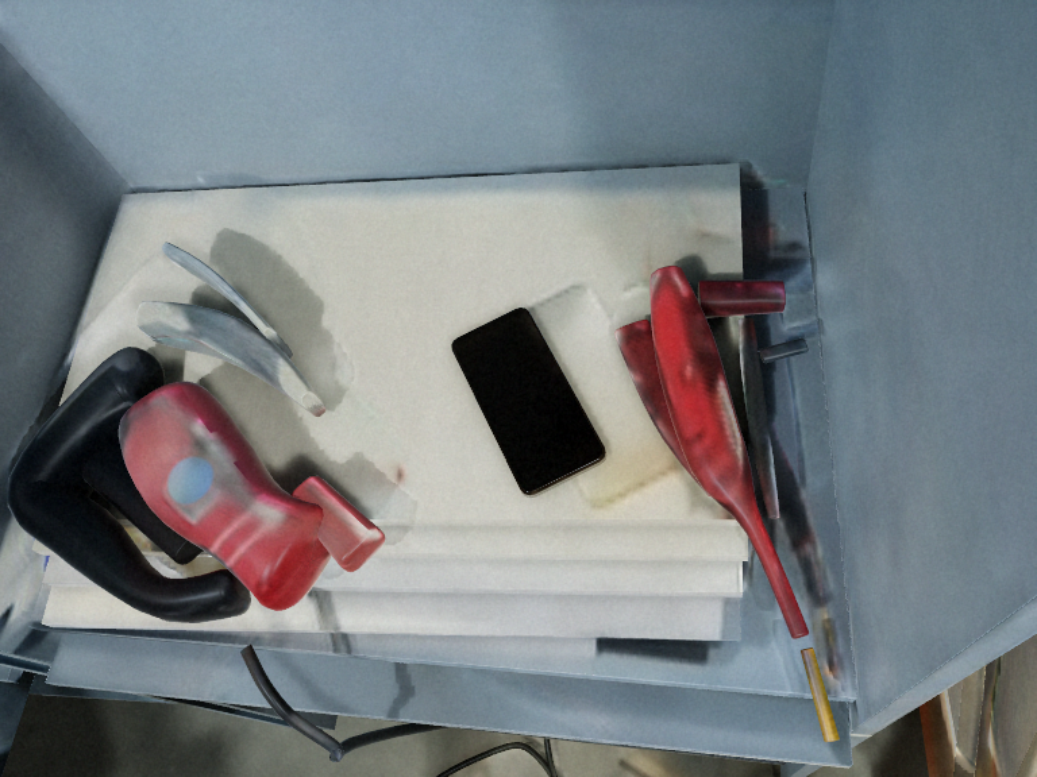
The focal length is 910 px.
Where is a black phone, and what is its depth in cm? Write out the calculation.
Location: (534, 378)
Endpoints: (486, 422), (568, 381)
Apparent span = √((568 - 486)² + (422 - 381)²) = 92 px
True span ≈ 6.8 cm
Depth = focal length × true span / apparent span = 910 × 6.8 / 92 = 67.3 cm
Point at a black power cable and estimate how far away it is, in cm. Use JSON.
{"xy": [249, 650], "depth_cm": 61.3}
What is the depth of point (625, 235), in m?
0.742
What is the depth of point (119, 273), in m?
0.825
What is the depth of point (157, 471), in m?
0.639
